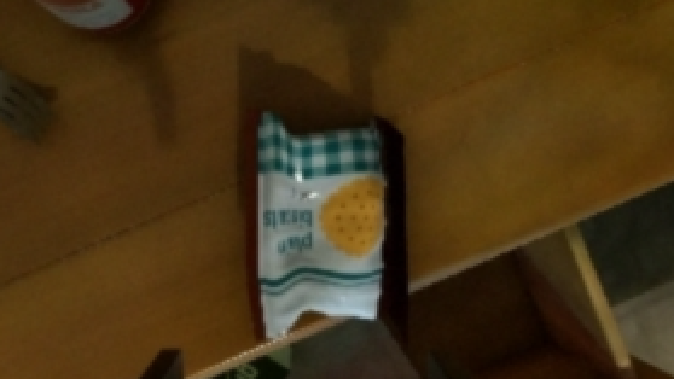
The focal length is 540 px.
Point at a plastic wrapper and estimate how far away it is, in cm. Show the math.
Position in the image: (344, 208)
Endpoints: (246, 226), (405, 226)
Size in the image = 405 - 246 = 159 px
Actual size ~ 7.7 cm
Depth = focal length * actual size / size in the image = 540 * 7.7 / 159 = 26.2 cm
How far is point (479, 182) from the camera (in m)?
0.274
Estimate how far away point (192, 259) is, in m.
0.272
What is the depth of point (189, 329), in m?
0.275
